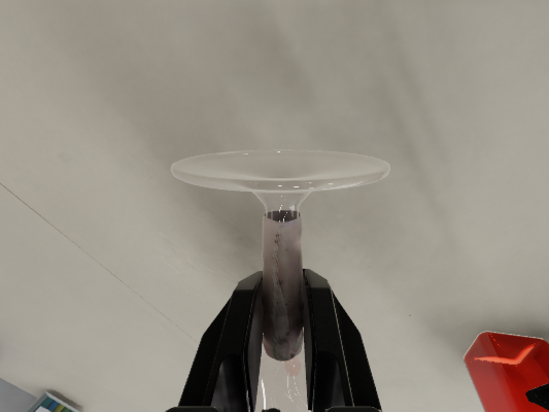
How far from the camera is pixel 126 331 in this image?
0.300 meters

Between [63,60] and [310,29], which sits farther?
[63,60]

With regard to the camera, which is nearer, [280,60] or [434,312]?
[280,60]

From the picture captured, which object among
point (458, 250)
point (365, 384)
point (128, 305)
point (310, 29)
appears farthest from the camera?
point (128, 305)

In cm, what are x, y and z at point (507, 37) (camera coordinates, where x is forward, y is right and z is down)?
(11.2, 10.4, -7.5)

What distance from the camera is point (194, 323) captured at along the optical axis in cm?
27.1

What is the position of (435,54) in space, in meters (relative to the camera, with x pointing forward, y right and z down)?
(0.121, 0.076, -0.072)

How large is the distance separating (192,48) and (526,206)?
21.0 centimetres

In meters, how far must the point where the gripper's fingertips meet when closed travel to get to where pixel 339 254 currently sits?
0.083

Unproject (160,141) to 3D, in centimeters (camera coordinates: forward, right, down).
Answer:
(17.2, -7.2, -4.1)

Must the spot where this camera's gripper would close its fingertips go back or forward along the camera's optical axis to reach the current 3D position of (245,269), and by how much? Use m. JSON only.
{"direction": "forward", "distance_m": 0.095}

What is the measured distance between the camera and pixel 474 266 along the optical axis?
0.177 metres

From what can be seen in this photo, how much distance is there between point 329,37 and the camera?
126 millimetres

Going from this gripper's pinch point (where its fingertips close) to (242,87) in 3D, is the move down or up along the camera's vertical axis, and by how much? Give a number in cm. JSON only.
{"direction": "up", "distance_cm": 9.6}

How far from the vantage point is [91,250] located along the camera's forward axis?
239mm

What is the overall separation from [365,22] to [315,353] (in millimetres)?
138

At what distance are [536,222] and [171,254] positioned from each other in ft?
0.843

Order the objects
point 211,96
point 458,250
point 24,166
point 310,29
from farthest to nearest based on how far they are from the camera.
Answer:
point 24,166, point 458,250, point 211,96, point 310,29

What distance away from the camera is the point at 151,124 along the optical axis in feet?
0.546

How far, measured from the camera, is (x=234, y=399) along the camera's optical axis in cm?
7.5

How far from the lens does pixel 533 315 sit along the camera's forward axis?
0.624 feet

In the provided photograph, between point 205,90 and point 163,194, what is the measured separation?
0.081m

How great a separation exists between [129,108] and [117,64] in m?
0.023

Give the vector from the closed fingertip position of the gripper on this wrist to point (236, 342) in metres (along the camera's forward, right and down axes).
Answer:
(-0.050, -0.015, 0.006)

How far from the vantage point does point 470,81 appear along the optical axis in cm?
12.4

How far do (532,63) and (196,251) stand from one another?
0.761 ft
